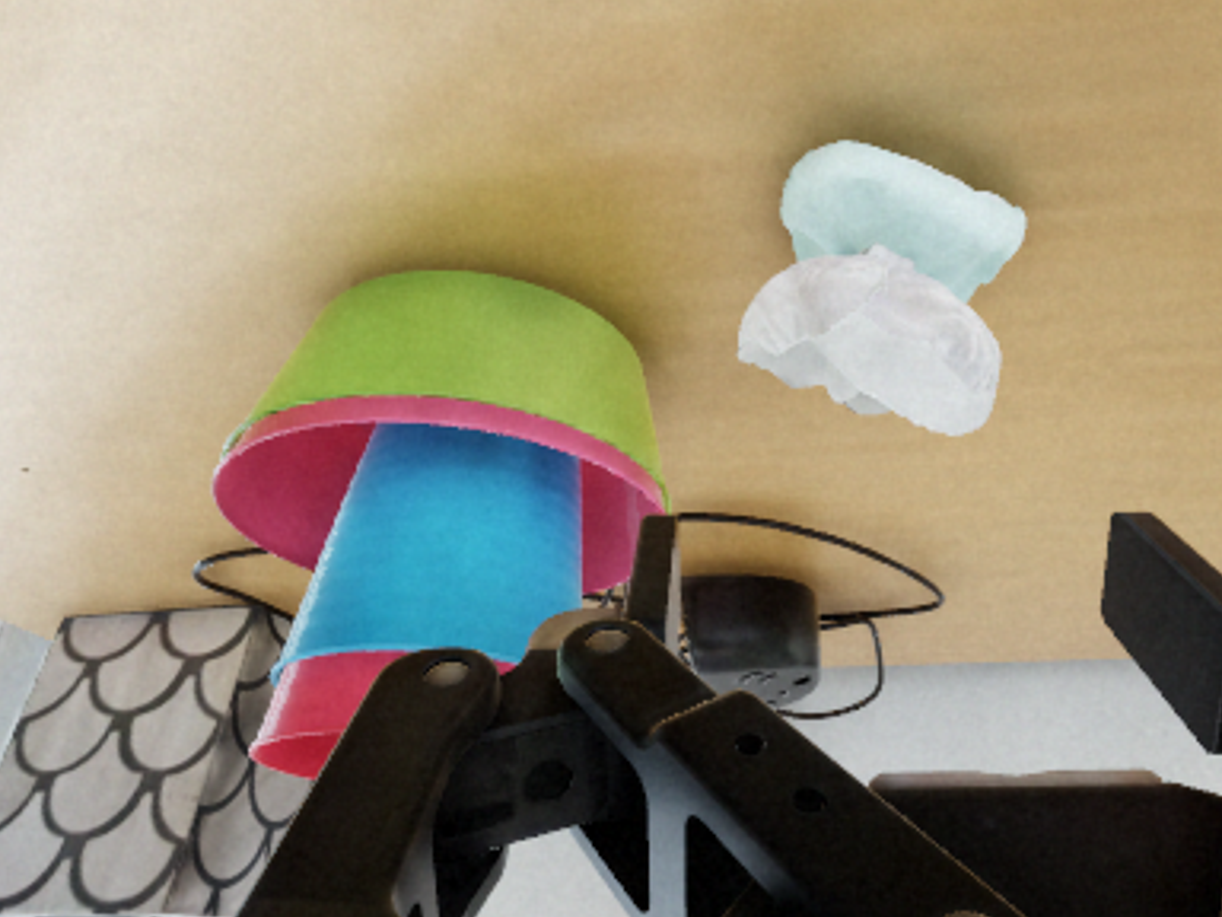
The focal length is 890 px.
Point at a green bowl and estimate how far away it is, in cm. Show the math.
Position in the image: (517, 342)
Edges: (289, 359), (648, 400)
Size in the image = sqrt((648 - 289)^2 + (400 - 359)^2) = 361 px
Actual size: about 9.0 cm
Distance from the camera = focal length * actual size / size in the image = 890 * 9.0 / 361 = 22.2 cm
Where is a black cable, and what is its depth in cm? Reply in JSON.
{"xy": [832, 619], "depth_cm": 44.9}
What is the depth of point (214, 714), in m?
0.413
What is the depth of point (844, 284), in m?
0.157
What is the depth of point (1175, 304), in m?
0.248
